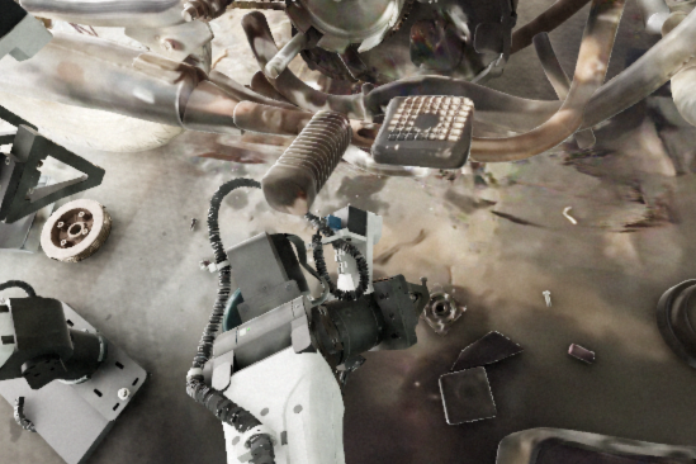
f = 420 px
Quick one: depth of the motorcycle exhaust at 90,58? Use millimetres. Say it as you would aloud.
Four hundred fourteen millimetres
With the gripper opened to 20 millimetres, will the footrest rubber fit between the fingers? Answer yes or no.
No
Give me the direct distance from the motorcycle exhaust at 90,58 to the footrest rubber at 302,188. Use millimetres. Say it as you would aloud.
Two hundred eighty-seven millimetres
